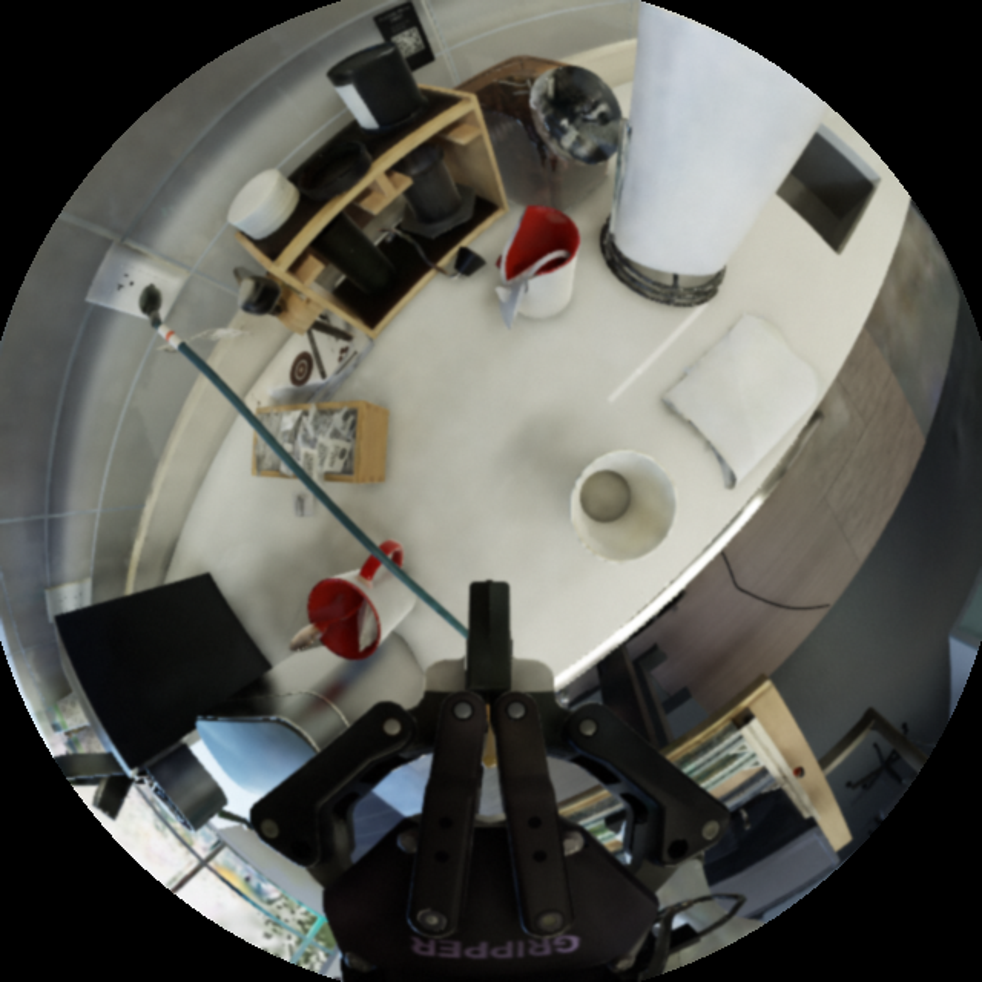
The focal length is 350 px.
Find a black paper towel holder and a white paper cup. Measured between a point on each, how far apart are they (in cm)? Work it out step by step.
Black paper towel holder: at (674, 289), depth ≈ 31.4 cm
White paper cup: at (617, 484), depth ≈ 36.3 cm
Offset in the image plane ≈ 22.9 cm
Depth offset = 36.3 - 31.4 = 4.9 cm
Distance = sqrt(offset in the image plane^2 + depth offset^2) = sqrt(22.9^2 + 4.9^2) = 23.4 cm
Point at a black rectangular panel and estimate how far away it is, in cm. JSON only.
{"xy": [163, 668], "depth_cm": 30.4}
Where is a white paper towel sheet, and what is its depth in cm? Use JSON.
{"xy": [752, 404], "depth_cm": 32.5}
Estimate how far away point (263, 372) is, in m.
0.446
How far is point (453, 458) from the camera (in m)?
0.401
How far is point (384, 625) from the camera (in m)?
0.317
